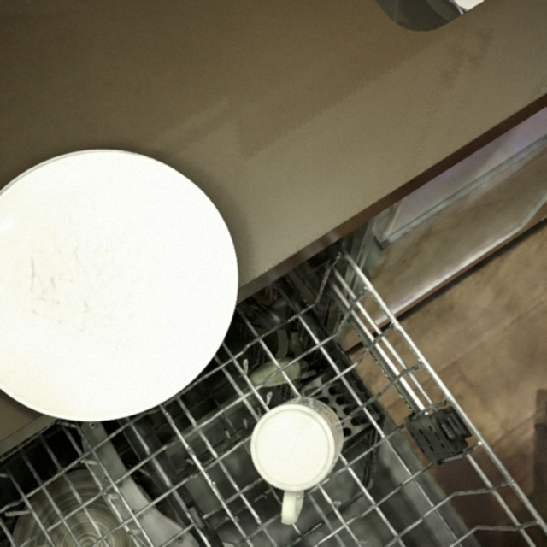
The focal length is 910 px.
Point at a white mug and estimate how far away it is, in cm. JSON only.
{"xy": [288, 444], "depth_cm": 86.5}
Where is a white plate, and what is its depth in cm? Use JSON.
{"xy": [102, 285], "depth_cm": 65.8}
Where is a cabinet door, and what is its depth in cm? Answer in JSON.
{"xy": [408, 251], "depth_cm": 101.6}
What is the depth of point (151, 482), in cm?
115.6
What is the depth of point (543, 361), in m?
1.59
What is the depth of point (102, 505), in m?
1.12
